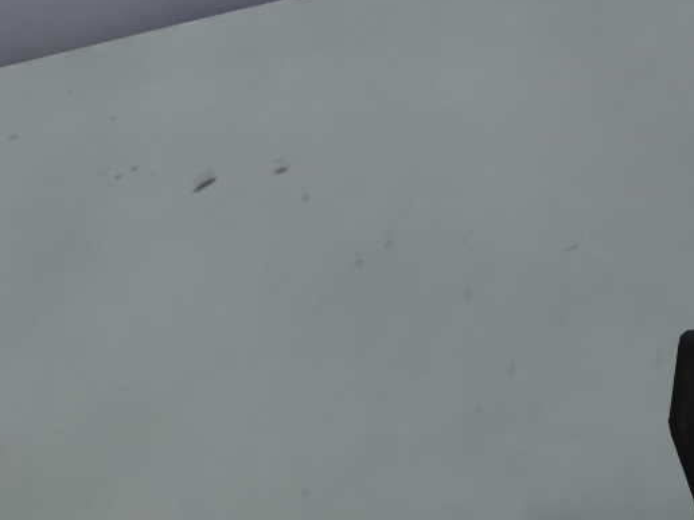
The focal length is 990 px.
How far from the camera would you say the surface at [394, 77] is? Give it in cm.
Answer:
63.3 centimeters
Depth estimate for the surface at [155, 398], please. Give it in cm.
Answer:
51.5 centimeters
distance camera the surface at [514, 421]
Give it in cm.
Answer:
44.1 centimeters
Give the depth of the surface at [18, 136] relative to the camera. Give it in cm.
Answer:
73.2 centimeters
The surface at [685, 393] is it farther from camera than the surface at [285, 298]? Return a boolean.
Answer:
False
